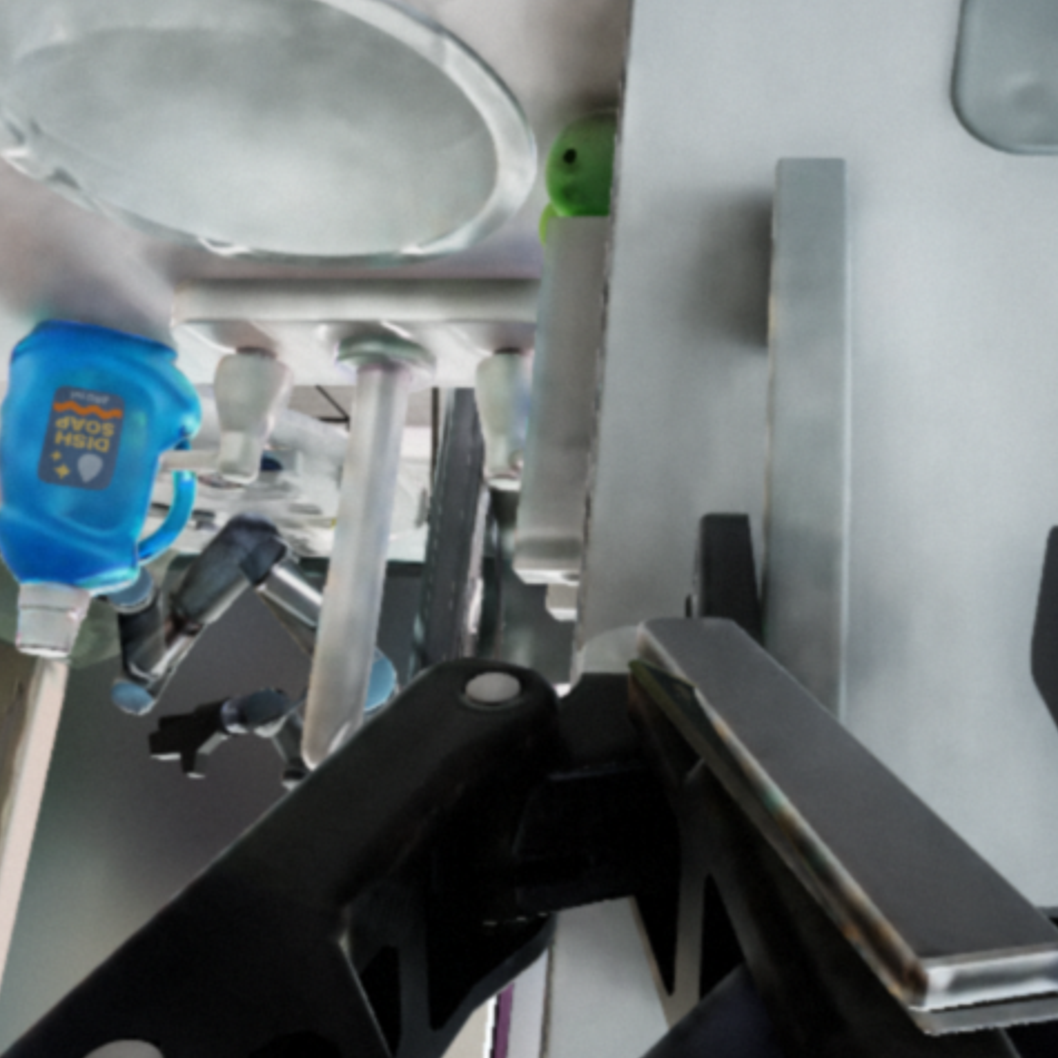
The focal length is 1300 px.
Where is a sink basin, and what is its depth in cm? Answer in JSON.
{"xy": [134, 123], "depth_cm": 42.1}
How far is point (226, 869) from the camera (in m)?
0.09
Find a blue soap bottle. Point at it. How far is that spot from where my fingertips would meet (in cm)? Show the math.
Where the fingertips would meet: at (891, 578), depth ≈ 17.0 cm
Blue soap bottle: at (99, 422), depth ≈ 49.8 cm
Forward = object depth - fingertip depth = 49.8 - 17.0 = 32.8 cm
Right of the fingertips ≈ -24.6 cm
Down from the fingertips ≈ -2.6 cm
Distance = √(forward² + right² + down²) = √(32.8² + (-24.6)² + (-2.6)²) = 41.1 cm
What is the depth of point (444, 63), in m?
0.34
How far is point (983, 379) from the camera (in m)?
0.20
